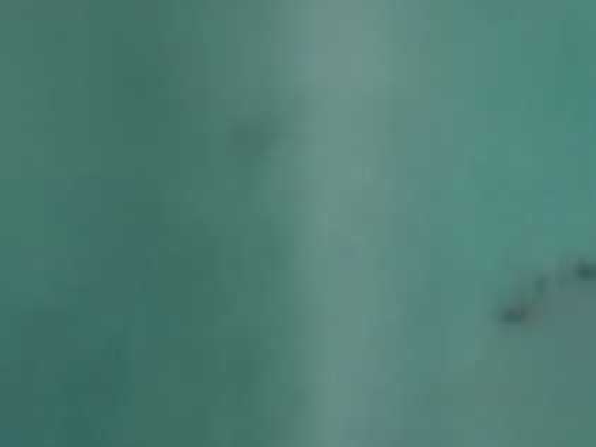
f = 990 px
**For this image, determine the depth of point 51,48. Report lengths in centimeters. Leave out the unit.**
26.1

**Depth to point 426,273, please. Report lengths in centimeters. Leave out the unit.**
26.3

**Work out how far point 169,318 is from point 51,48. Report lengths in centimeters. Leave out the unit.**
7.8

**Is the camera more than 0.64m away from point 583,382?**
nope

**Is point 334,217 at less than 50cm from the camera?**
yep

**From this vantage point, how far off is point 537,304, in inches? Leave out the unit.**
10.4

